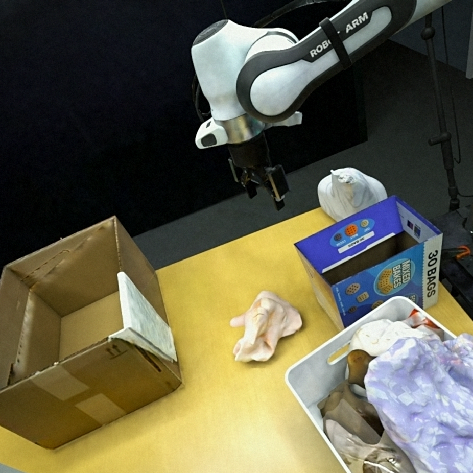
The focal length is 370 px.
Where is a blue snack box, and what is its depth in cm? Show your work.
Position in the image: (373, 238)
Edges: (316, 296), (442, 236)
Span in pixels = √((442 - 316)² + (296 - 236)²) = 140 px
Physical span ≈ 29.9 cm
Distance from the camera = focal length · physical span / span in pixels = 370 · 29.9 / 140 = 79.0 cm
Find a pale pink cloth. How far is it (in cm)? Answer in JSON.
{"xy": [269, 317], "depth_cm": 88.7}
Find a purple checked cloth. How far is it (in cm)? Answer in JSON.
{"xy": [470, 407], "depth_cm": 55.8}
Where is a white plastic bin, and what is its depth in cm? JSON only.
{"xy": [316, 373], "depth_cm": 74.2}
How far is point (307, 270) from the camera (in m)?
0.86
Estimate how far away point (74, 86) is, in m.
2.07
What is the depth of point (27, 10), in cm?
181.5
